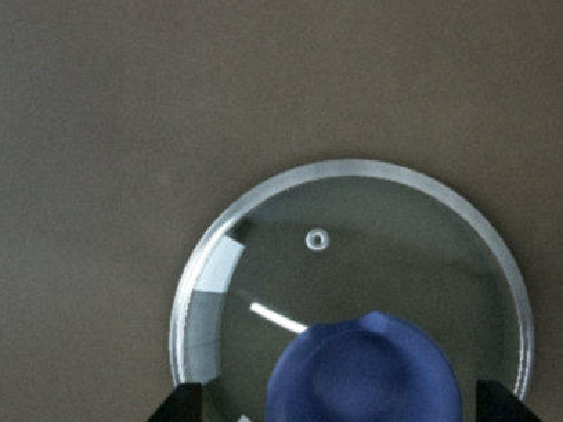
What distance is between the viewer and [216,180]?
156mm

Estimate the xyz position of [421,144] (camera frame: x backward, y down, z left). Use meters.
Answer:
(-0.137, -0.035, -0.074)

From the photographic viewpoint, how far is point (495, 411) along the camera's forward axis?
0.067 metres

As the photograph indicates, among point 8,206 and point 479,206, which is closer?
point 479,206

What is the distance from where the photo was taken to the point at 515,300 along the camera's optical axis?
11.3 cm

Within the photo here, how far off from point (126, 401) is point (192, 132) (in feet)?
0.475

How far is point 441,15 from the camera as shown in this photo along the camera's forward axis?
0.451 ft

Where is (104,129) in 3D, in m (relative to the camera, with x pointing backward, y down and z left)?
(-0.168, -0.043, 0.089)

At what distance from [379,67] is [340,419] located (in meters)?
0.161

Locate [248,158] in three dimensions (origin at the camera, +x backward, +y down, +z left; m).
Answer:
(-0.153, -0.027, 0.014)

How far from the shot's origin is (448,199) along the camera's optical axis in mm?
121

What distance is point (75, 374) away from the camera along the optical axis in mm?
166

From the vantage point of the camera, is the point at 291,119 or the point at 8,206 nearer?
the point at 291,119

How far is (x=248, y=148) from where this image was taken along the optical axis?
15.4cm

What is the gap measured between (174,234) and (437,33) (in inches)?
6.80

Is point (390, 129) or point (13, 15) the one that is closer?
point (390, 129)

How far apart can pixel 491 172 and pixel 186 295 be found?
164mm

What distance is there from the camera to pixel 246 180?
153 millimetres

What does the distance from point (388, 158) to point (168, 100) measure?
0.119m

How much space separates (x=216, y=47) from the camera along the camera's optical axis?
0.519 feet

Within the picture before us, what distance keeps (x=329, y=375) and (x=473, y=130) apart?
13.5 cm
